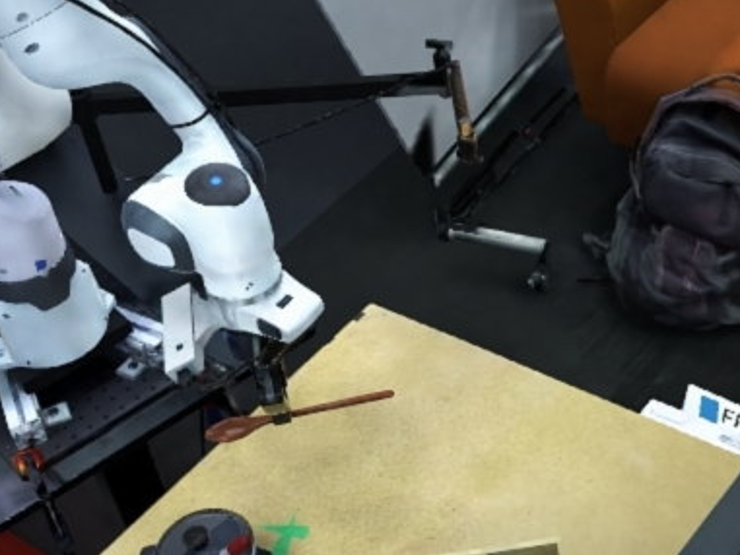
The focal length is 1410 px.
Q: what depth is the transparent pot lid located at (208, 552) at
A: 1.61 meters
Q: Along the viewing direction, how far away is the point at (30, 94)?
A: 1.72 meters
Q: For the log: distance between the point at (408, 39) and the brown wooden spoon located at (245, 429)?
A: 1.74 meters
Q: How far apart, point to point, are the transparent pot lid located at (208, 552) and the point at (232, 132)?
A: 0.48 meters
